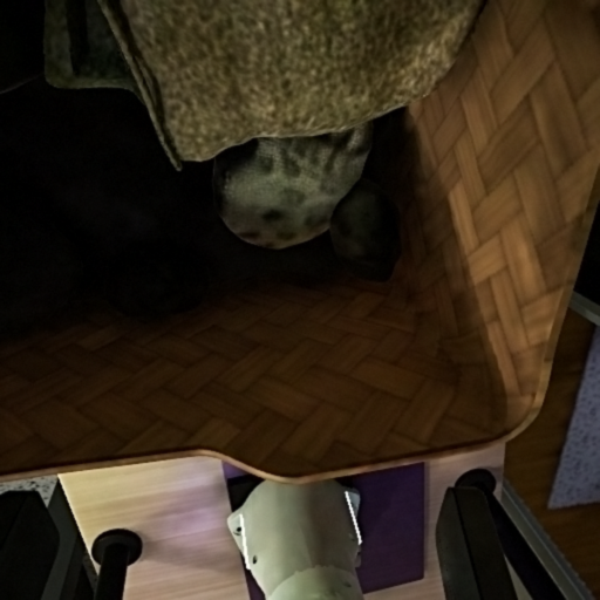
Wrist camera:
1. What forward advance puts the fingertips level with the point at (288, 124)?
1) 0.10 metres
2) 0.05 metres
1
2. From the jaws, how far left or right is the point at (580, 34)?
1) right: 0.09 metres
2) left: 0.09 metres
1
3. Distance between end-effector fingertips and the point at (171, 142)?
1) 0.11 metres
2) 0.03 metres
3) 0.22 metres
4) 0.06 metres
1
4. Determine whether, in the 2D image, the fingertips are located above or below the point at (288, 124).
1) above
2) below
2
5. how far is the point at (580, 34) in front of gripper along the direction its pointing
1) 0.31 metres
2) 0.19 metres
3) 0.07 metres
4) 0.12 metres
3
